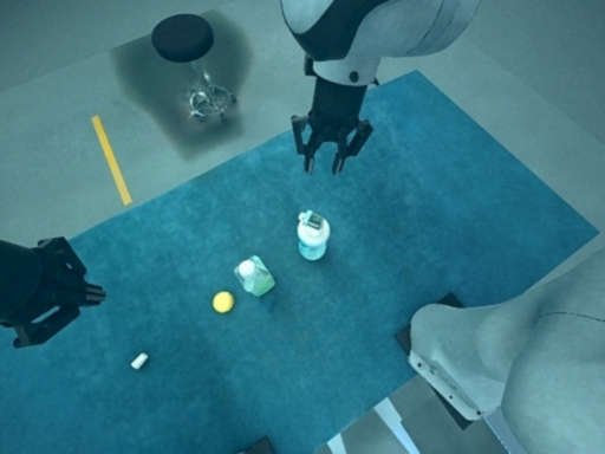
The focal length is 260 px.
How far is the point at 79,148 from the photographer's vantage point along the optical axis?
1.683 m

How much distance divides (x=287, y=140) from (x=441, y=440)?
139.2 cm

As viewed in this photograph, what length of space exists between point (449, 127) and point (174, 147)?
158.6cm

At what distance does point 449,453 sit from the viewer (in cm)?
109.3

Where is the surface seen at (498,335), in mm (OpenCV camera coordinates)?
(267, 148, 349)

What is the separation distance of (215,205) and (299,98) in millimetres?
1420

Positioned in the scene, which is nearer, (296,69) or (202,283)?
(202,283)

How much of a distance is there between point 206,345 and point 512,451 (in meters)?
1.182

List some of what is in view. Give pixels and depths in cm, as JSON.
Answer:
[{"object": "clear bottle", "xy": [262, 280], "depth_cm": 50.0}, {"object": "stool", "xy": [166, 37], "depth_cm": 121.8}]

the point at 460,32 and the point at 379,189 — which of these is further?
the point at 379,189

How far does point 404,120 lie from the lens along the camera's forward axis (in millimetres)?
784

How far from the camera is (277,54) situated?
1969 millimetres

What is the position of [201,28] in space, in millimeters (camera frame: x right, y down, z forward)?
(-488, -955, 1235)

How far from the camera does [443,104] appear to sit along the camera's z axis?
80.4 centimetres

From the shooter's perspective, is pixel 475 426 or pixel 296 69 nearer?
pixel 475 426

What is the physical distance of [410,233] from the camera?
655 mm

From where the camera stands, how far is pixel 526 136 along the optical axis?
1.668m

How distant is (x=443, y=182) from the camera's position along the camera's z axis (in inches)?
27.78
